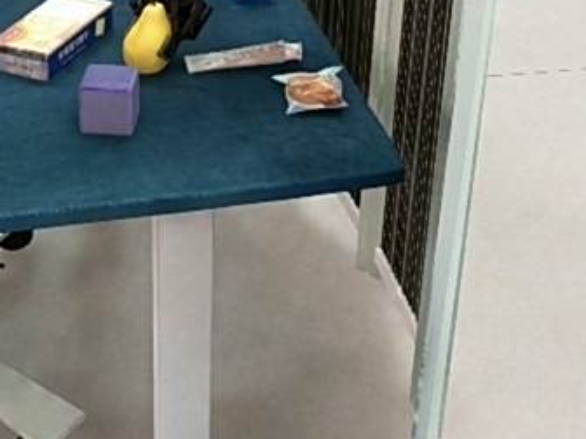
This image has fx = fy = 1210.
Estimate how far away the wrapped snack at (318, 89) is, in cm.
183.7
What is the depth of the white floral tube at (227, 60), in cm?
187.0
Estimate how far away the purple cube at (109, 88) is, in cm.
167.7
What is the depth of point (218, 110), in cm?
174.6
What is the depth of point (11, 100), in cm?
173.3
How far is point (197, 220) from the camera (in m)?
1.688
